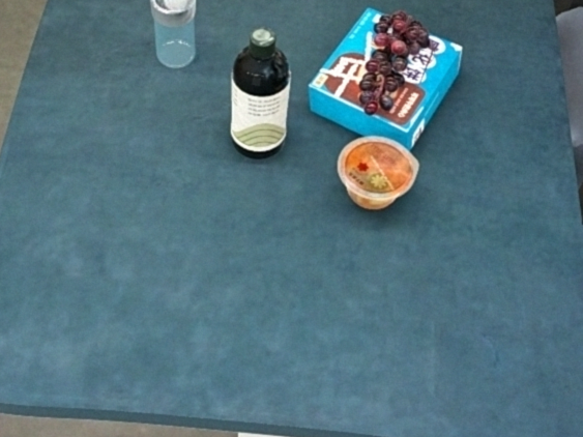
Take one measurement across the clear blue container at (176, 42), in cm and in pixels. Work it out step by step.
Actual size ≈ 5.1 cm
Edge pixels: (155, 44), (194, 42)
Size in pixels = √((194 - 155)² + (44 - 42)²) = 39 px
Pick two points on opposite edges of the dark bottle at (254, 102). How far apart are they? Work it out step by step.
Actual size ≈ 6.5 cm
Edge pixels: (232, 101), (287, 105)
Size in pixels = √((287 - 232)² + (105 - 101)²) = 55 px
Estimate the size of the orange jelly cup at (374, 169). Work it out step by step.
Actual size ≈ 8.6 cm
Edge pixels: (350, 195), (400, 144)
Size in pixels = √((400 - 350)² + (195 - 144)²) = 71 px
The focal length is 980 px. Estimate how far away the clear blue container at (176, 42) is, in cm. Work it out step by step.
Distance from the camera = focal length · actual size / size in pixels = 980 · 5.1 / 39 = 128.2 cm
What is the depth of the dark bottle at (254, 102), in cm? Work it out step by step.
Distance from the camera = focal length · actual size / size in pixels = 980 · 6.5 / 55 = 115.8 cm
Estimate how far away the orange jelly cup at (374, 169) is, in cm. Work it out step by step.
Distance from the camera = focal length · actual size / size in pixels = 980 · 8.6 / 71 = 118.7 cm
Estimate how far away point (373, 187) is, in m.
1.125
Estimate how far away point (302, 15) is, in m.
1.357
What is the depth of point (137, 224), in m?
1.155
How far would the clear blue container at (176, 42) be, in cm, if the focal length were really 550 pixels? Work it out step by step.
Distance from the camera = focal length · actual size / size in pixels = 550 · 5.1 / 39 = 71.9 cm
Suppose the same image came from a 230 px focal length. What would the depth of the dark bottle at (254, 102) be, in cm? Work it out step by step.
Distance from the camera = focal length · actual size / size in pixels = 230 · 6.5 / 55 = 27.2 cm
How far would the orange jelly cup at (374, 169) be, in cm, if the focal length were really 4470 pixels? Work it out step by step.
Distance from the camera = focal length · actual size / size in pixels = 4470 · 8.6 / 71 = 541.4 cm
